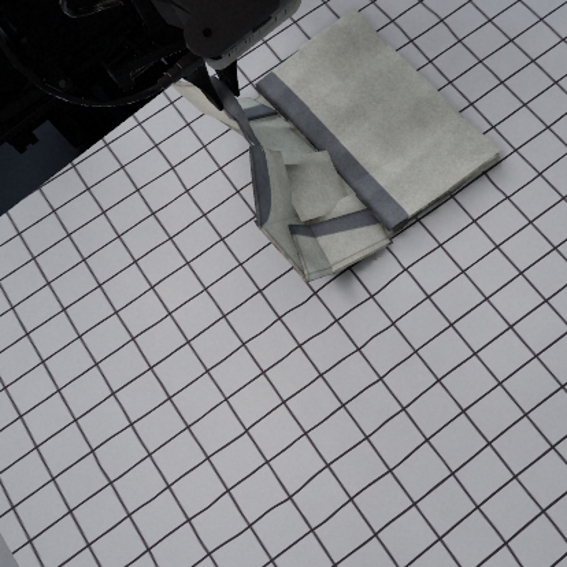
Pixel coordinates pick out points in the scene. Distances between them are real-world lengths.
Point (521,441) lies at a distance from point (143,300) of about 0.439m.
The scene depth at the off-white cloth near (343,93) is 0.657m.
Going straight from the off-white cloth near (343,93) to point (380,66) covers 0.059m.
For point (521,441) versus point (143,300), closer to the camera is point (521,441).
